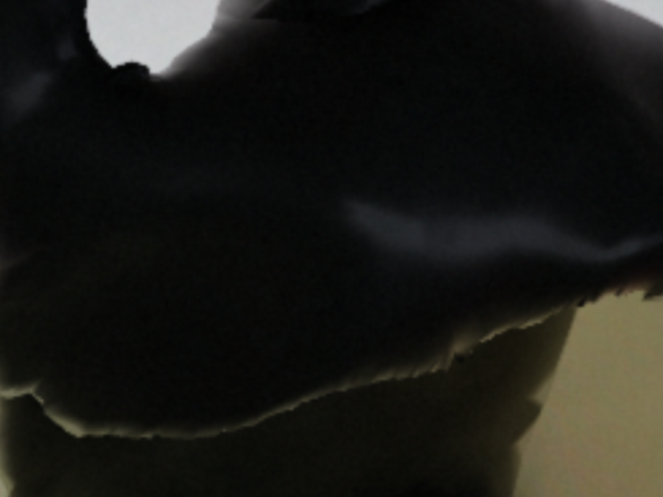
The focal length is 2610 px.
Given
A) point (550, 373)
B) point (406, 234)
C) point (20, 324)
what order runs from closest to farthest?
point (406, 234) → point (20, 324) → point (550, 373)

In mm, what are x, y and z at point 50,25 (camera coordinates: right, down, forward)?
(-74, -59, 687)

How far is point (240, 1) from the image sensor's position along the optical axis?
0.73m

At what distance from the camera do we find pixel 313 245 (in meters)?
0.69

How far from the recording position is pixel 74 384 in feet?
2.53

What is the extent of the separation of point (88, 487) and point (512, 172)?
0.783ft

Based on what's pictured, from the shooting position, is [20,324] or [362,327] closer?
[362,327]

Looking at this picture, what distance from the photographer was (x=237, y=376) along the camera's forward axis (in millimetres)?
737

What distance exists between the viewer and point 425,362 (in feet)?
2.35

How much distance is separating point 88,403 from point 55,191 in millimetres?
93

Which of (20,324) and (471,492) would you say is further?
(471,492)

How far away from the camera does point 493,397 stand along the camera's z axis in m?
0.91

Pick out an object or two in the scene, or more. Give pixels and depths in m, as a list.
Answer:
- tied black bag (224,302): 0.724 m

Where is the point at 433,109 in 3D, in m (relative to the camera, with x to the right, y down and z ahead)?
(0.026, -0.036, 0.681)

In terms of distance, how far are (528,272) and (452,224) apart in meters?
0.03

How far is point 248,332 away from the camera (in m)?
0.73

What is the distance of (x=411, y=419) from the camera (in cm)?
88.9

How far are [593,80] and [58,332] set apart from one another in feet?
0.57
